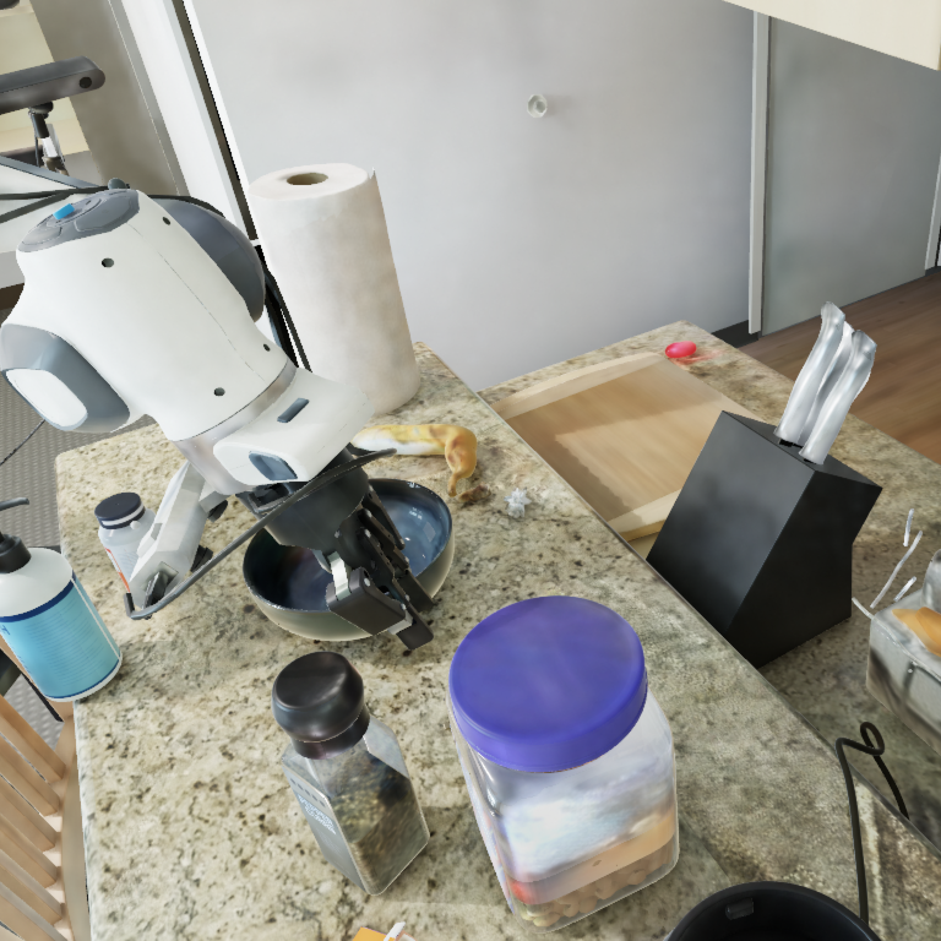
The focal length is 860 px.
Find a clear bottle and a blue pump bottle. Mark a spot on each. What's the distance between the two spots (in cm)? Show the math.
Clear bottle: at (366, 792), depth ≈ 52.5 cm
Blue pump bottle: at (49, 608), depth ≈ 68.8 cm
Gap across the image ≈ 30.8 cm
Depth gap = 68.8 - 52.5 = 16.3 cm
Distance = sqrt(gap across the image^2 + depth gap^2) = sqrt(30.8^2 + 16.3^2) = 34.8 cm
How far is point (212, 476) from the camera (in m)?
0.529
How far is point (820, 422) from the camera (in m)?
0.750
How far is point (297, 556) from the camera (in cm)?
83.2
